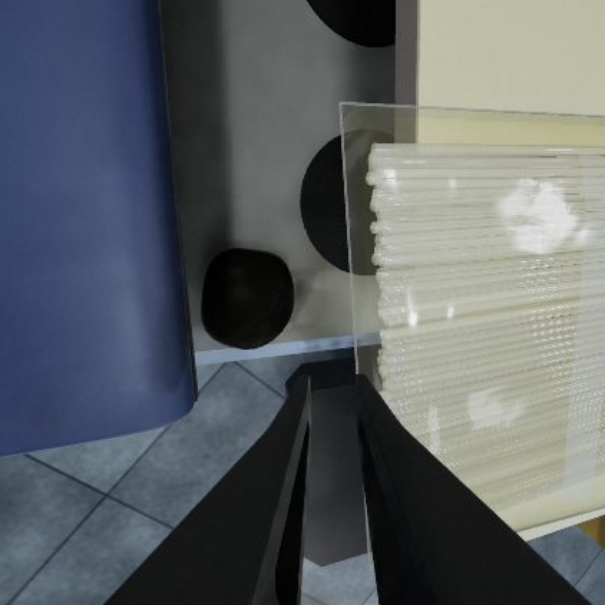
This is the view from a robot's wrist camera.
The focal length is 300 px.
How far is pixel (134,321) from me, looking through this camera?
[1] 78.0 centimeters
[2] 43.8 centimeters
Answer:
[2]
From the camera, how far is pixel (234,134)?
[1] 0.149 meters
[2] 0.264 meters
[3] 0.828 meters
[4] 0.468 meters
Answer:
[3]
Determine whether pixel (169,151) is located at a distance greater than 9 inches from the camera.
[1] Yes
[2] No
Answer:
[1]
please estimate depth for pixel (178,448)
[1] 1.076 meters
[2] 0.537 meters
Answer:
[1]
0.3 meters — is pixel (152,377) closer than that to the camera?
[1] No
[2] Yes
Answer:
[1]
